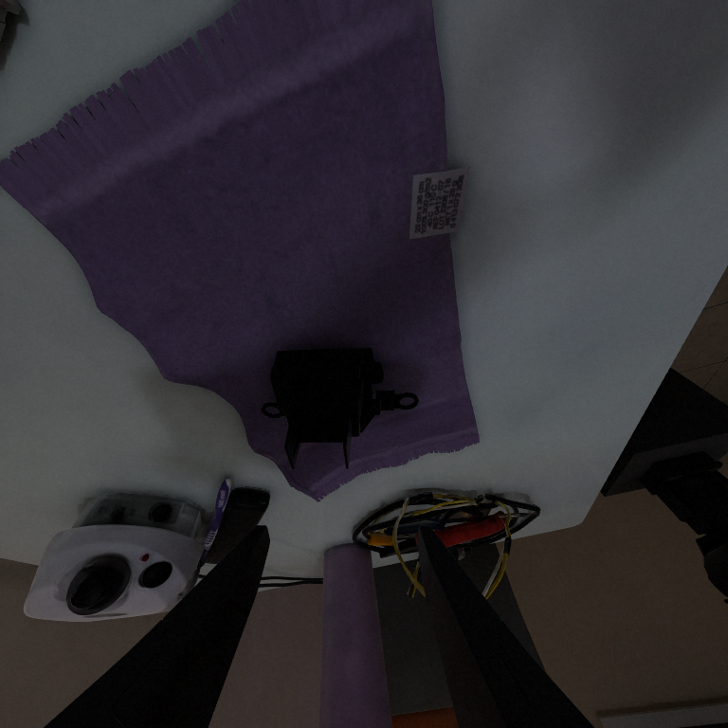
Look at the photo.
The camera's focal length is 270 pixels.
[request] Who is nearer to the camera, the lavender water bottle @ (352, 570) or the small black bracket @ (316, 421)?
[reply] the small black bracket
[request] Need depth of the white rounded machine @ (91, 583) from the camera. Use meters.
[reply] 0.218 m
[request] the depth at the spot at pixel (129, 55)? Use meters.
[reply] 0.096 m
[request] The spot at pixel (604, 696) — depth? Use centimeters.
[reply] 107.4 cm
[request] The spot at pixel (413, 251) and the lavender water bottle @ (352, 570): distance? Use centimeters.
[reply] 47.5 cm
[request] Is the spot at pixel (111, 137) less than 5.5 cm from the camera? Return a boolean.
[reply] false
